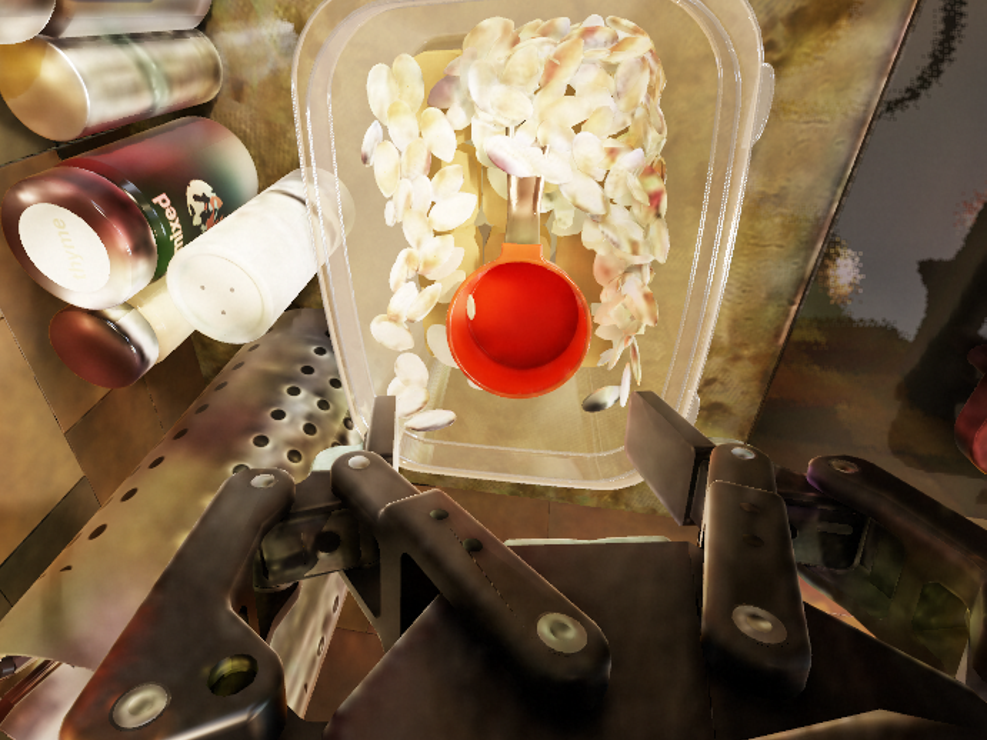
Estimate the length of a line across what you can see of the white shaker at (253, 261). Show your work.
Real size: about 3.7 cm
Edge pixels: (224, 218), (286, 308)
Size in pixels = sqrt((286 - 224)^2 + (308 - 218)^2) = 109 px
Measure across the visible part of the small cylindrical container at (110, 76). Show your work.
Real size: about 2.9 cm
Edge pixels: (107, 34), (110, 128)
Size in pixels = sqrt((110 - 107)^2 + (128 - 34)^2) = 94 px
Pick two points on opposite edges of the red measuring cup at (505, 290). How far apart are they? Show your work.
Real size: about 4.4 cm
Edge pixels: (447, 311), (563, 270)
Size in pixels = sqrt((563 - 447)^2 + (311 - 270)^2) = 123 px
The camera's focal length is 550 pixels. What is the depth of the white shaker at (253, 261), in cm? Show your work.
Depth = focal length * real size / size in pixels = 550 * 3.7 / 109 = 18.7 cm
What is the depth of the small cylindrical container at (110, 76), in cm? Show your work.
Depth = focal length * real size / size in pixels = 550 * 2.9 / 94 = 17.0 cm
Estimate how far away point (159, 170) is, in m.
0.193
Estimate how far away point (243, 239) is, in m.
0.176
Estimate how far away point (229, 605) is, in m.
0.078
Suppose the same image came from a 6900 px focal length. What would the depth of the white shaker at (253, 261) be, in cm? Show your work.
Depth = focal length * real size / size in pixels = 6900 * 3.7 / 109 = 234.2 cm
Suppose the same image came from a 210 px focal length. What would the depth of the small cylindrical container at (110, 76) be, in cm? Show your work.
Depth = focal length * real size / size in pixels = 210 * 2.9 / 94 = 6.5 cm
